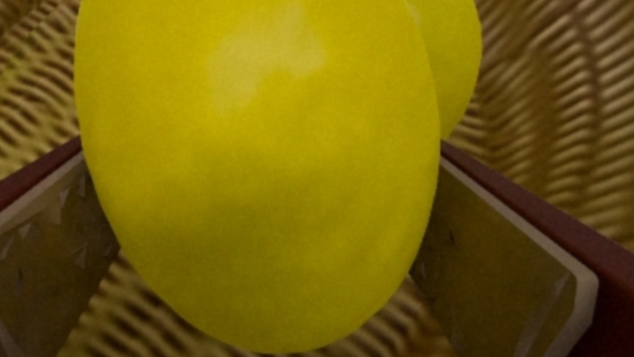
### What distance separates the yellow lemon @ [242, 98] from the camera?
About 3.5 cm from the camera.

### Between the surface at [63, 58] and the surface at [386, 351], what's closest to the camera?
The surface at [386, 351] is nearer the lens.

### Work out how far the yellow lemon @ [242, 98] is from the surface at [530, 130].
That's roughly 13.0 cm.

### Find the distance between the surface at [530, 130] and the camera.
The camera is 13.9 cm from the surface at [530, 130].

### Does the surface at [514, 23] sit beyond the 7.5 cm mark from the camera? True or false?
True.

### how far apart the surface at [63, 58] and the surface at [498, 23]
roughly 17.7 cm

